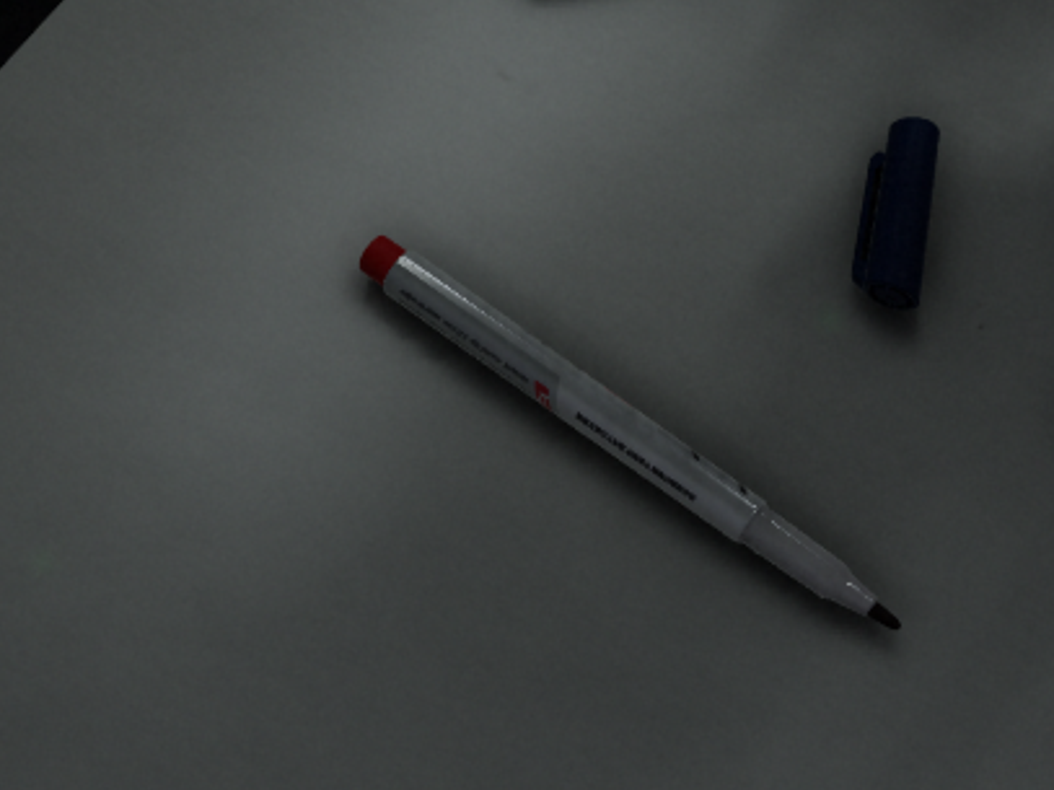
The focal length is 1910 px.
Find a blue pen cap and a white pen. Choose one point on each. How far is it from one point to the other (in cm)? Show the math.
Blue pen cap: pixel (918, 143), depth ~ 40.5 cm
White pen: pixel (485, 338), depth ~ 39.7 cm
Difference across the image ~ 10.1 cm
Depth difference = 40.5 - 39.7 = 0.8 cm
Distance = sqrt(difference across the image**2 + depth difference**2) = sqrt(10.1**2 + 0.8**2) = 10.1 cm
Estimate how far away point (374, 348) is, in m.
0.409
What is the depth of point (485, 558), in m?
0.393
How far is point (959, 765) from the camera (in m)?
0.376
